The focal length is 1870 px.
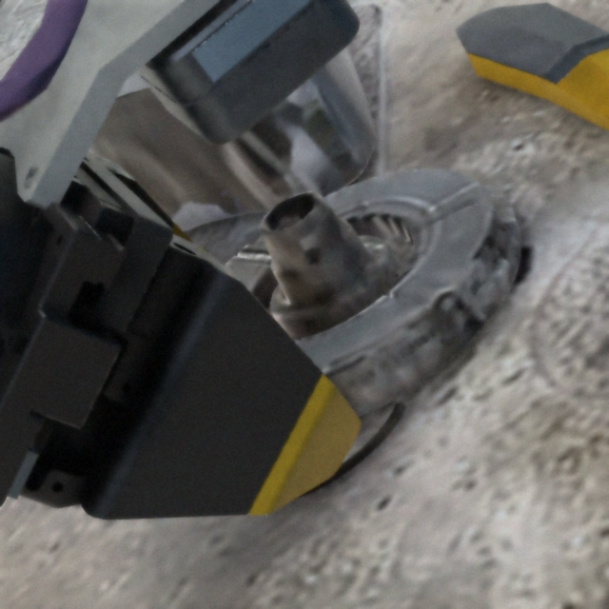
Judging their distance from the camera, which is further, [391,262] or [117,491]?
[391,262]

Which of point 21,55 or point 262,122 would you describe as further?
point 262,122

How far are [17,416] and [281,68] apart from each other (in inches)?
3.55

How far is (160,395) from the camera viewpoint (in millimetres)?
396

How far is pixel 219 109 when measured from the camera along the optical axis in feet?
1.27

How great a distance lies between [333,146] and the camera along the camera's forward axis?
57.4cm

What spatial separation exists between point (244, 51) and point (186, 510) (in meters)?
0.10

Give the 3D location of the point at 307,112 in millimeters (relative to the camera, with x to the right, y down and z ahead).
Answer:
(1, -58, 568)

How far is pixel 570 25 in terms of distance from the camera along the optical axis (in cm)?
57.1

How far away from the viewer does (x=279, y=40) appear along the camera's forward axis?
38.5 centimetres

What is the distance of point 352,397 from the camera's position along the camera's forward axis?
472 mm

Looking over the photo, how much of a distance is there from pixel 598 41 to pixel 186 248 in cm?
19.7

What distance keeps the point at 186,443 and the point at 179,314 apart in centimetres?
2.8

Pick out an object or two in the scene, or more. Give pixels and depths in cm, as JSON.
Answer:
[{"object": "thin black curved strip", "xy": [349, 461], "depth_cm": 45.8}]

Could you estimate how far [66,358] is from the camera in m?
0.37

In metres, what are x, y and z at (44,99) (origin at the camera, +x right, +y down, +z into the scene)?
(-0.055, -0.044, 0.397)

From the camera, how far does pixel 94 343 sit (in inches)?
14.53
